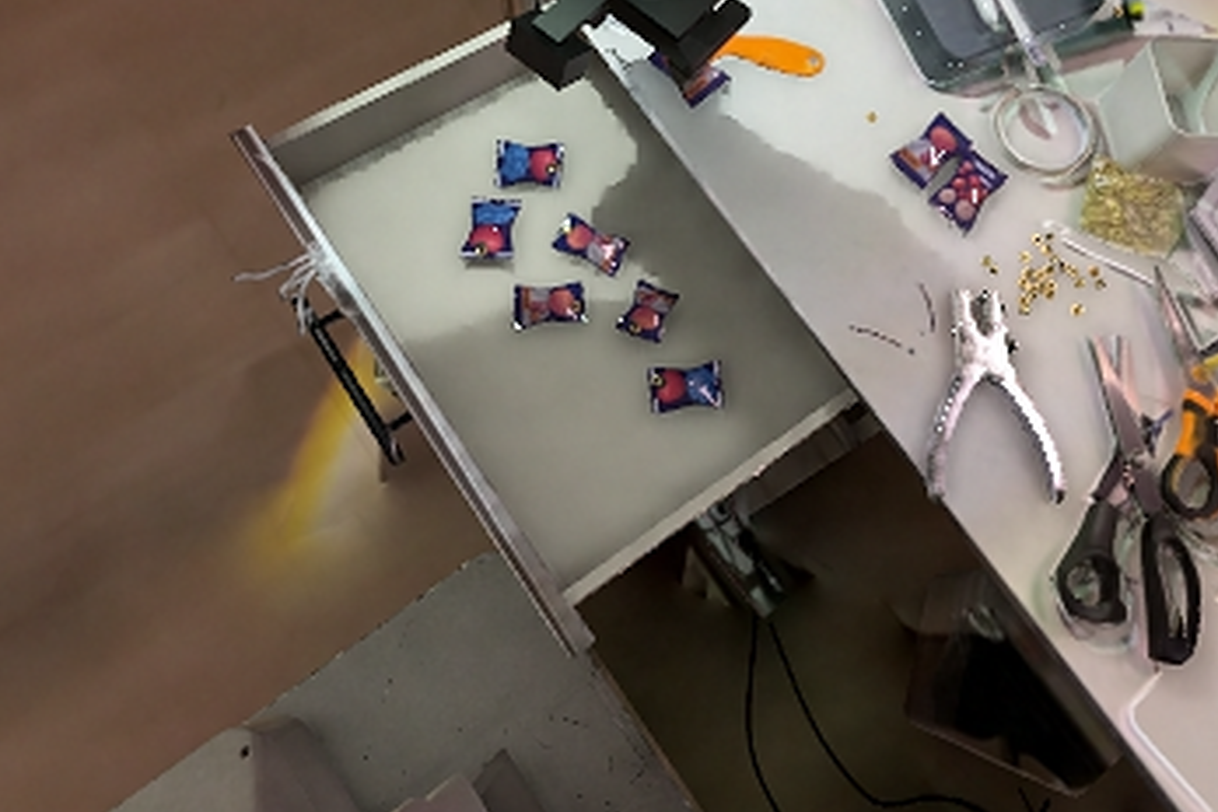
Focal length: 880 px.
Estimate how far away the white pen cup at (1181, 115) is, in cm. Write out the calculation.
Actual span ~ 11.7 cm
Endpoints: (1156, 39), (1202, 177)
Span in the image = sqrt((1202 - 1156)**2 + (177 - 39)**2) = 145 px
Distance = focal length * actual span / span in the image = 880 * 11.7 / 145 = 71.0 cm
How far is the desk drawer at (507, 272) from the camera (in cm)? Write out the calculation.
Actual span ~ 41.7 cm
Endpoints: (368, 87), (692, 520)
Span in the image = sqrt((692 - 368)**2 + (520 - 87)**2) = 541 px
Distance = focal length * actual span / span in the image = 880 * 41.7 / 541 = 67.8 cm
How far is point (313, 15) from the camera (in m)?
1.50
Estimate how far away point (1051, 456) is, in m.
0.61
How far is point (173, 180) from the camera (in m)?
1.37
